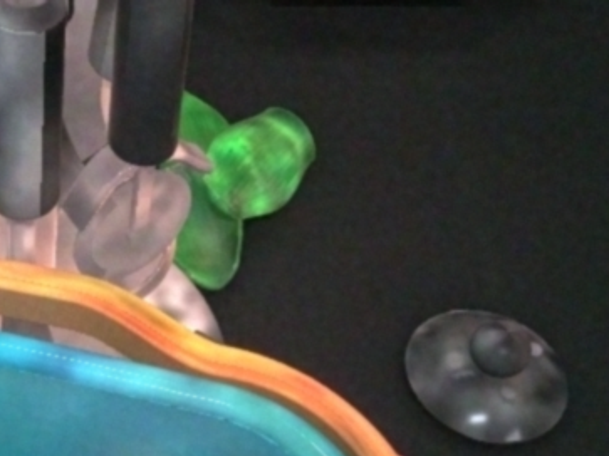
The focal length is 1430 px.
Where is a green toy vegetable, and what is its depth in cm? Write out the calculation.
Position in the image: (277, 138)
Opposite edges: (240, 121), (278, 208)
Apparent span = √((278 − 240)² + (208 − 121)²) = 95 px
Physical span ≈ 3.7 cm
Distance from the camera = focal length × physical span / apparent span = 1430 × 3.7 / 95 = 55.7 cm
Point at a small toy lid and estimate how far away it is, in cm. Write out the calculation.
Position in the image: (460, 351)
Opposite edges: (410, 338), (561, 414)
Apparent span = √((561 − 410)² + (414 − 338)²) = 169 px
Physical span ≈ 5.6 cm
Distance from the camera = focal length × physical span / apparent span = 1430 × 5.6 / 169 = 47.4 cm
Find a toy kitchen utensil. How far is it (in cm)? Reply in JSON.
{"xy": [17, 136], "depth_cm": 33.1}
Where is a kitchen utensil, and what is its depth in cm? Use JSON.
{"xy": [141, 72], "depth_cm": 34.2}
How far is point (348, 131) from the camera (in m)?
0.566
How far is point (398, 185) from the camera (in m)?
0.550
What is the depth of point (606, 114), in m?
0.587
